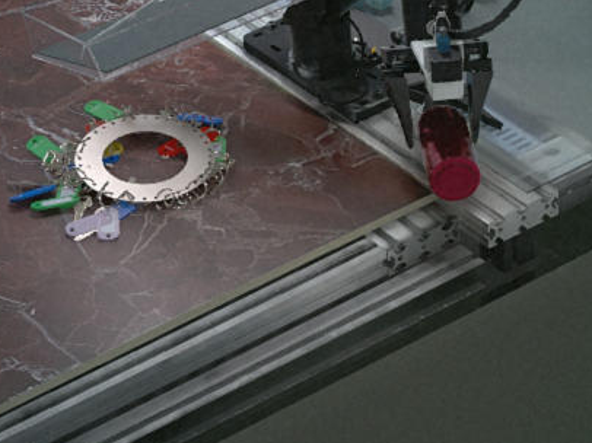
What depth does the camera see the large keyring at (76, 162) at? [meters] Number only.
3.41
Determine whether the spot at pixel (61, 252) or the spot at pixel (560, 357) is closer to the camera.
spot at pixel (560, 357)
Estimate how far from the lens the spot at pixel (339, 152) is. [meters] Number only.
3.43
Work out how far the spot at pixel (219, 299) is from the camera's viewpoint. [meters] Number only.
3.24
